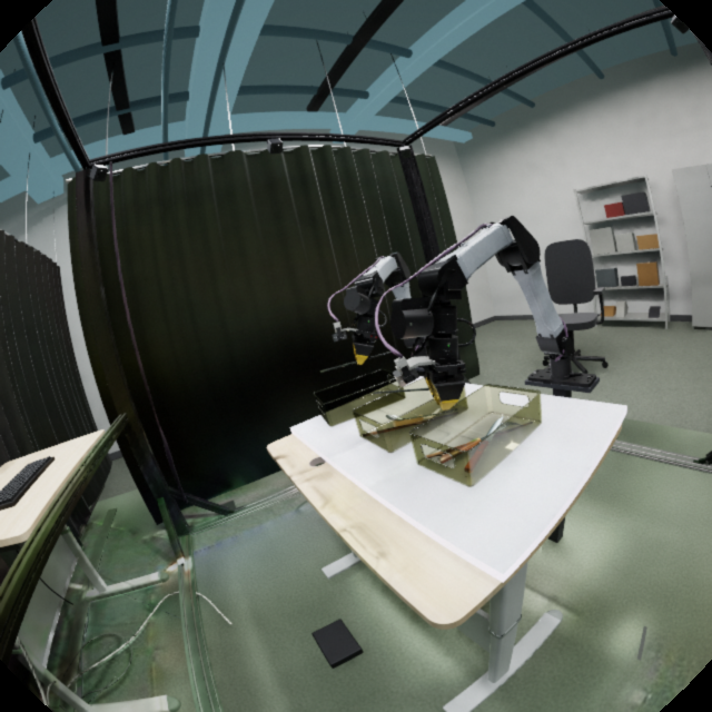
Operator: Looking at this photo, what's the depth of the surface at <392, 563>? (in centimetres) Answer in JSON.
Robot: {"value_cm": 40.2}
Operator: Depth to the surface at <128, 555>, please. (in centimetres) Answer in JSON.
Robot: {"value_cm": 120.2}
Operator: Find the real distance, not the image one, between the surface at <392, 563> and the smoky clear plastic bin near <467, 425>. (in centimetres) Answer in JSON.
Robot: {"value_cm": 38.1}
